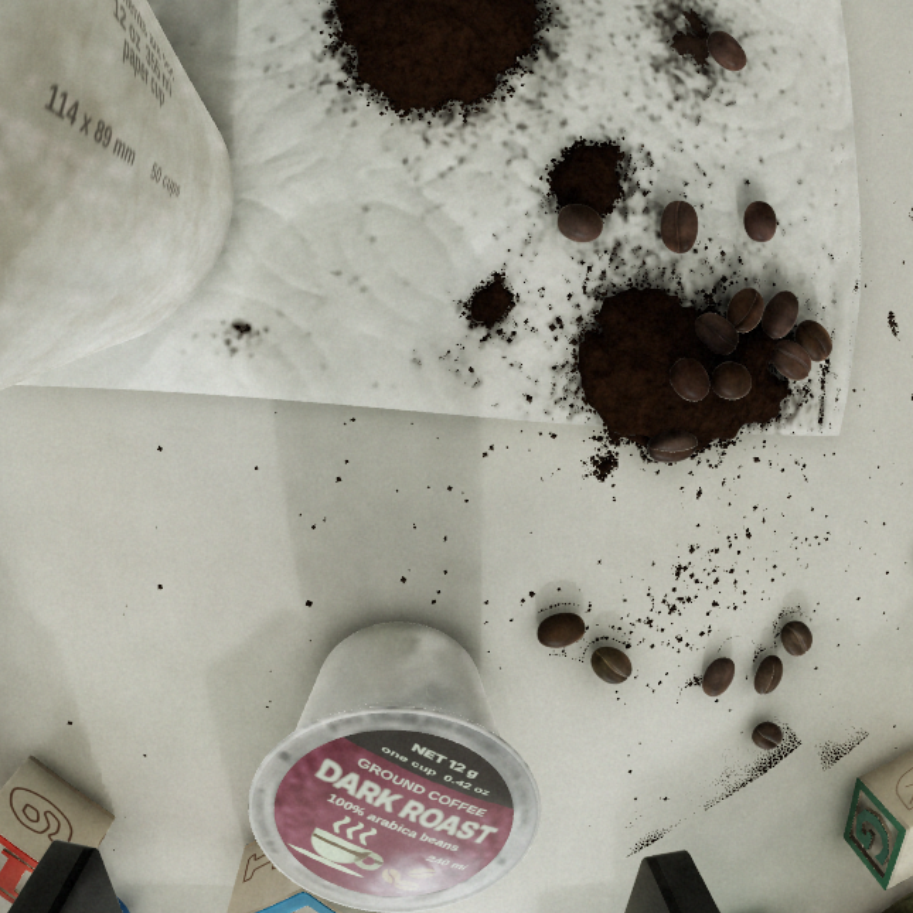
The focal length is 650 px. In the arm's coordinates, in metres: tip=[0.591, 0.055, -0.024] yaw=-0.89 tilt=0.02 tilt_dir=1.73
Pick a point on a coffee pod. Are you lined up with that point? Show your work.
Coffee pod: pixel (387, 833)
Where the gripper would land: (370, 831)
Error right in the image ≈ 0.004 m
Error up in the image ≈ 0.000 m
Image right, in the arm's axes = (cos(yaw), sin(yaw)) = (cos(-0.89), sin(-0.89)) = (0.629, -0.777)
Image up, in the arm's axes = (-sin(yaw), cos(yaw)) = (0.777, 0.629)
Move = error right · image right + error up · image up = 0.004 · (0.629, -0.777) + 0.000 · (0.777, 0.629) = (0.003, -0.003) m
Goal = tip + move = (0.591, 0.055) + (0.003, -0.003) = (0.594, 0.052) m
Length of the move = √(0.003² + (-0.003)²) = 0.004 m
Lined up (within 0.02 m)? 0.004 < 0.02, so yes
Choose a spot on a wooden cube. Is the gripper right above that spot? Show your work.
Wooden cube: pixel (891, 830)
Where the gripper would land: (370, 831)
Error right in the image ≈ 0.150 m
Error up in the image ≈ -0.056 m
Image right, in the arm's axes = (cos(yaw), sin(yaw)) = (cos(-0.89), sin(-0.89)) = (0.629, -0.777)
Image up, in the arm's axes = (-sin(yaw), cos(yaw)) = (0.777, 0.629)
Move = error right · image right + error up · image up = 0.150 · (0.629, -0.777) + (-0.056) · (0.777, 0.629) = (0.051, -0.152) m
Goal = tip + move = (0.591, 0.055) + (0.051, -0.152) = (0.642, -0.097) m
Length of the move = √(0.051² + (-0.152)²) = 0.160 m
Lined up (within 0.02 m)? 0.160 ≥ 0.02, so no
